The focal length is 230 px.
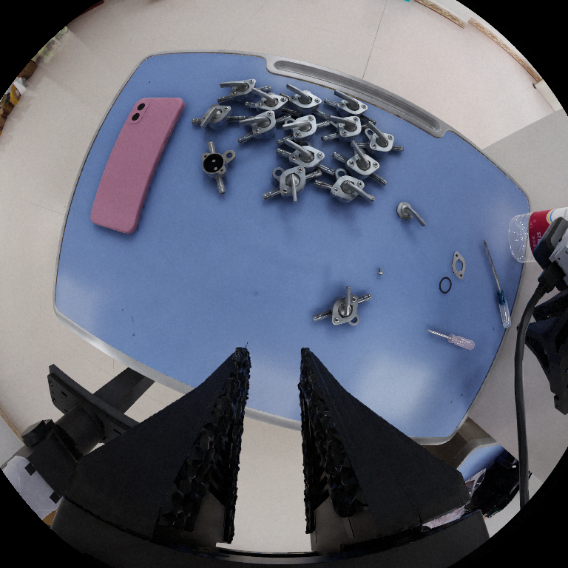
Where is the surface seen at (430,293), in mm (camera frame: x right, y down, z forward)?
(149, 9, 205)

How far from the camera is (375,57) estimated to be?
0.83 meters

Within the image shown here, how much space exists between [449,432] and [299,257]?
32.7cm

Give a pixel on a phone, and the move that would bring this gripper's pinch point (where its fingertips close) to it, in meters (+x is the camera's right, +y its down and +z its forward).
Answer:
(118, 201), offset (-0.164, -0.116, 0.089)

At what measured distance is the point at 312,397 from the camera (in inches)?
2.48

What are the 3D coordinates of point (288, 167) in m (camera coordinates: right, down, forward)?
(0.004, -0.105, 0.193)

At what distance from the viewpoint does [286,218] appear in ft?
0.65

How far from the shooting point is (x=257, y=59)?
0.18 m

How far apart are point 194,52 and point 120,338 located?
359 mm

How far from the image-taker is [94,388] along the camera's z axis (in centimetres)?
105.4

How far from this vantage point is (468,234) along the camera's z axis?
0.20 meters

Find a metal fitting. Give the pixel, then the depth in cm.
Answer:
(342,308), 19.0 cm

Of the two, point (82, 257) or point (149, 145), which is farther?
point (82, 257)

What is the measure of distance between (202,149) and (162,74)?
148mm

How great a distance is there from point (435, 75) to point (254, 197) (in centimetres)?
173.5

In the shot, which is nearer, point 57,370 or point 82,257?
point 82,257

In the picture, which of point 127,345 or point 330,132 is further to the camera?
point 127,345

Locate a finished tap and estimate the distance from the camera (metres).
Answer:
[310, 103], 0.171 metres

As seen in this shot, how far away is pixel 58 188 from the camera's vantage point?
0.91 metres

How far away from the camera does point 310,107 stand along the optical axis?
6.75 inches
